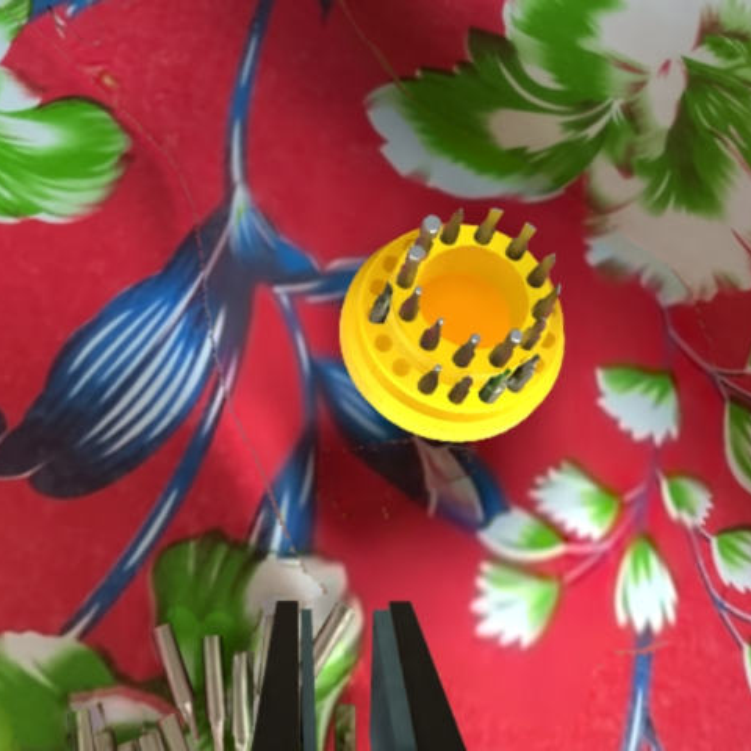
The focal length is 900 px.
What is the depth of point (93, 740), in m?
0.187
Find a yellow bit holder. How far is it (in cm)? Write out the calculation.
Position in the image: (434, 341)
Edges: (452, 214), (452, 440)
Apparent size = 440 - 214 = 226 px
True size ~ 5.3 cm
Depth = focal length * true size / apparent size = 900 * 5.3 / 226 = 21.1 cm
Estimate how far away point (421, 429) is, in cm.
21.4
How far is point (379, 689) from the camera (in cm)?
15.4
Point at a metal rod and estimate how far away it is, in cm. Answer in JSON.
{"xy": [348, 731], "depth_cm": 19.0}
